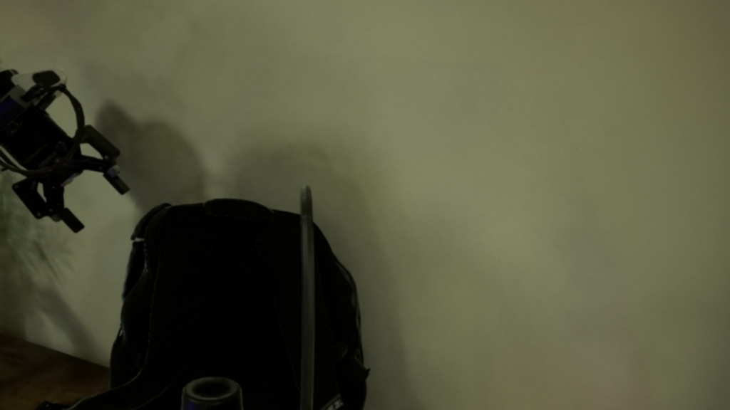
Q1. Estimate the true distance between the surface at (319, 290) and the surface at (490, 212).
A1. Approx. 9.9 in.

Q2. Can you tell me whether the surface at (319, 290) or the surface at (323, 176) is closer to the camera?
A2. The surface at (319, 290).

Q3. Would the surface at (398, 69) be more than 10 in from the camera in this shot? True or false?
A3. True.

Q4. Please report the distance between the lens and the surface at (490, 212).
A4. Approx. 29.2 in.

